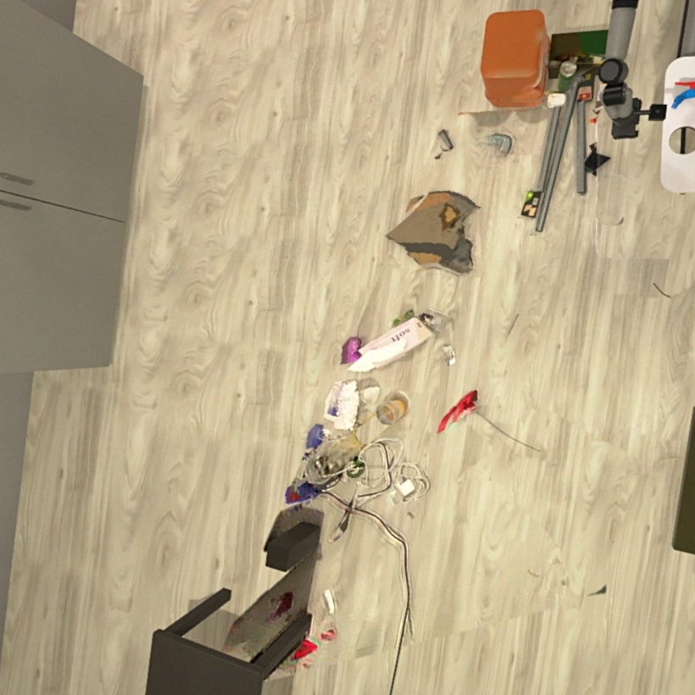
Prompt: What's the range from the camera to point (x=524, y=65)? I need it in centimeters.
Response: 193 centimeters

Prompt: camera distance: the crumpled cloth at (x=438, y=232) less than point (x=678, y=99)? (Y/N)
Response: N

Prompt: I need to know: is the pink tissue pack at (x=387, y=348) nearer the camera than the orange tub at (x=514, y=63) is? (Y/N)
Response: N

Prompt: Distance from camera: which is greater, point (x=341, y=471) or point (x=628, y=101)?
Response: point (x=341, y=471)

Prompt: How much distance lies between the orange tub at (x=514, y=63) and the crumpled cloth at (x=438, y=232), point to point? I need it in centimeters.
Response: 64 centimeters

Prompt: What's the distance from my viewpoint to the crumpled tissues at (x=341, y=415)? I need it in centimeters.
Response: 247 centimeters

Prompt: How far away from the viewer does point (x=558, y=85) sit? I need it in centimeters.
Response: 213 centimeters

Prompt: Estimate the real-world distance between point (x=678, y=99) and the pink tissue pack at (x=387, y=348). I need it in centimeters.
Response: 127 centimeters

